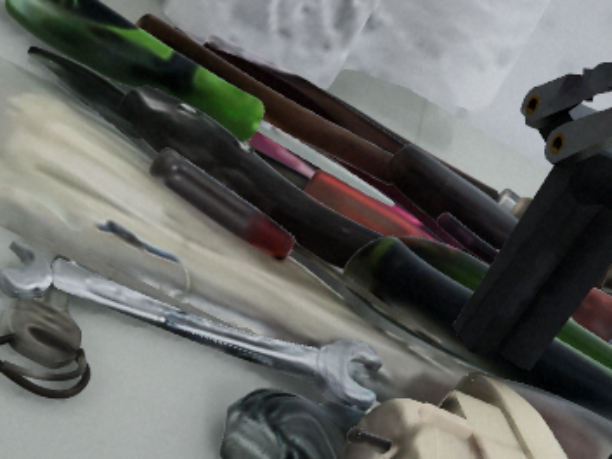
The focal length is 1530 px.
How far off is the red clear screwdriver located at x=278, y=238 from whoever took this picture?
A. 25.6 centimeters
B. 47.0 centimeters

B

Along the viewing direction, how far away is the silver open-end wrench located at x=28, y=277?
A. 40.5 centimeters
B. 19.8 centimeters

A

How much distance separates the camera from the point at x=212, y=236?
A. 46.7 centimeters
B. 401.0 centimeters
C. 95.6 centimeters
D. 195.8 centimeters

A

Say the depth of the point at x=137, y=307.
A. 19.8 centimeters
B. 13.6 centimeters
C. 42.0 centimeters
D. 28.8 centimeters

C

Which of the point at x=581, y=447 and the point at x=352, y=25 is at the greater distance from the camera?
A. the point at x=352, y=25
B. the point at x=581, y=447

A

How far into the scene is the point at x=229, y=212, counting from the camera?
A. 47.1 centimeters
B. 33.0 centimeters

A

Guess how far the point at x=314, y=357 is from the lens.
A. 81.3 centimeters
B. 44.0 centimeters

B

